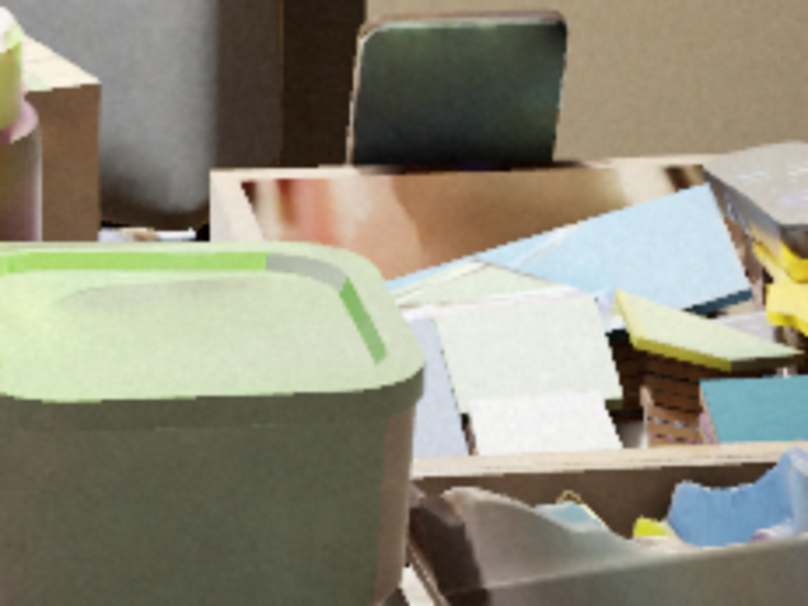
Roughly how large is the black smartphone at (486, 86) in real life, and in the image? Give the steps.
Physical size ≈ 7.7 cm
Opposite edges: (353, 90), (562, 84)
Size in pixels = √((562 − 353)² + (90 − 84)²) = 209 px
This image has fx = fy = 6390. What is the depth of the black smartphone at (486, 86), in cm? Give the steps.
Distance from the camera = focal length × physical size ÷ size in pixels = 6390 × 7.7 ÷ 209 = 235.4 cm
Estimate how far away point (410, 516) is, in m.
1.99
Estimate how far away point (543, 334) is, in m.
2.22
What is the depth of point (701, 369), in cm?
220.6
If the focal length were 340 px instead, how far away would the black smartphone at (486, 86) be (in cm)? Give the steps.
Distance from the camera = focal length × physical size ÷ size in pixels = 340 × 7.7 ÷ 209 = 12.5 cm
